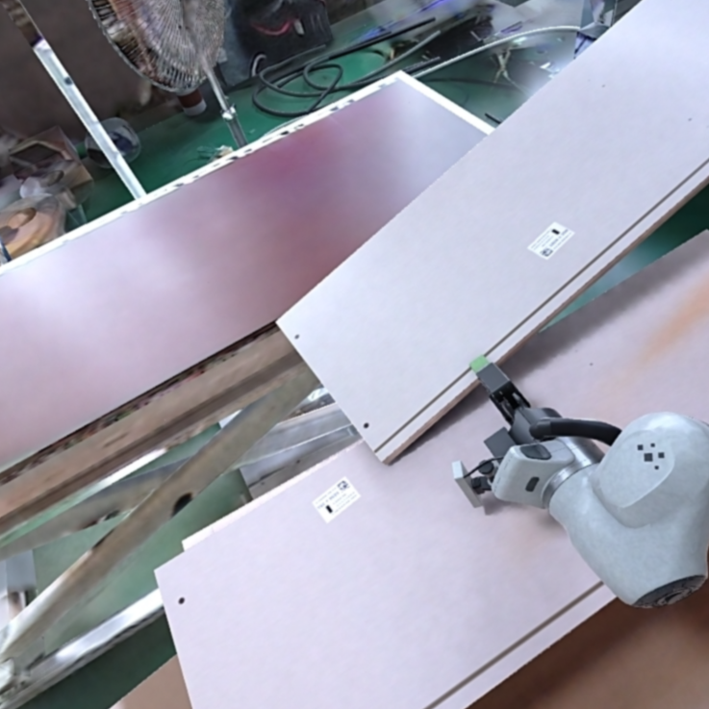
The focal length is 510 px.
Q: Please tell me the depth of the board at (494, 203) as seen from the camera.
A: ~33.1 inches
Q: camera to pixel (603, 219) distance pls
A: ~29.3 inches
Q: What's the camera's distance to the long thin post at (98, 133)?
A: ~74.5 inches
